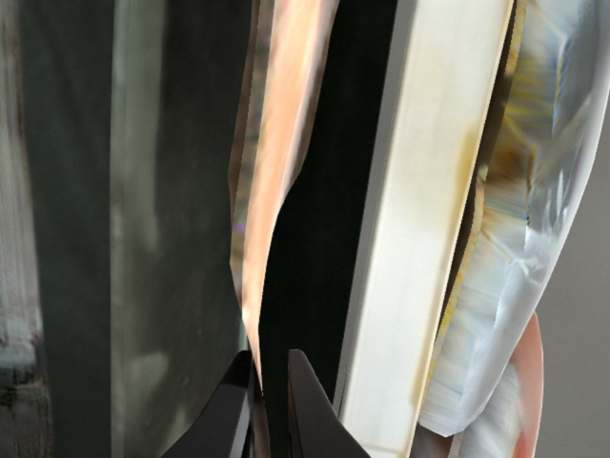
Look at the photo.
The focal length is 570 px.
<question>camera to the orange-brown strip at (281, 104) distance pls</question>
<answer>Roughly 9.5 cm from the viewpoint.</answer>
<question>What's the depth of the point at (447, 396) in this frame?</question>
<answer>Its depth is about 18.6 cm.</answer>
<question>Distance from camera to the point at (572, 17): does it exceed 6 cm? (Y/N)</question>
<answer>Y</answer>
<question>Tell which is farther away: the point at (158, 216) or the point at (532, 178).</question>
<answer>The point at (532, 178) lies farther out.</answer>
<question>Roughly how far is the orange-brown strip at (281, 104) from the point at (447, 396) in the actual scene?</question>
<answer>About 12.8 cm apart.</answer>
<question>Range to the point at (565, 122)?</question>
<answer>14.7 cm from the camera.</answer>
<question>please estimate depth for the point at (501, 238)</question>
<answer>It's 16.0 cm away.</answer>
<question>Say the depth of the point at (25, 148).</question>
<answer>That's 31.5 cm.</answer>
